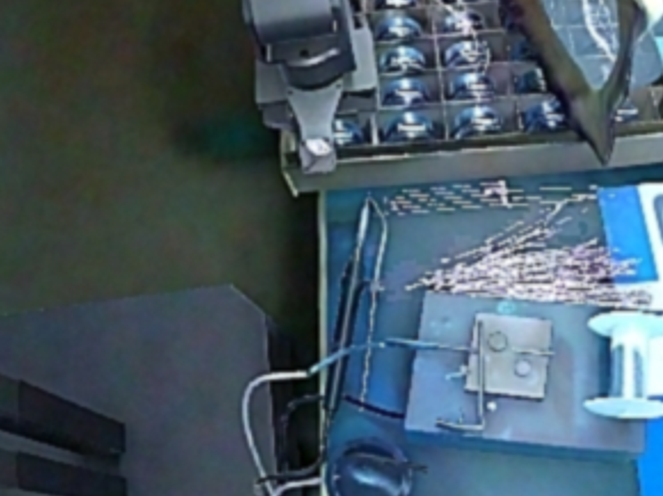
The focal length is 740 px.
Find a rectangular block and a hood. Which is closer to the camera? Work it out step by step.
Rectangular block: at (586, 376), depth ≈ 59.0 cm
Hood: at (609, 3), depth ≈ 67.6 cm
Comparison: 59.0 < 67.6
Closer: rectangular block
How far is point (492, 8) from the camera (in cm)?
75.9
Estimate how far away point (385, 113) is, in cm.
72.3
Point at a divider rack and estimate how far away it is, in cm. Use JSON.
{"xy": [403, 158], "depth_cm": 69.6}
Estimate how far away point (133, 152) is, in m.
1.707
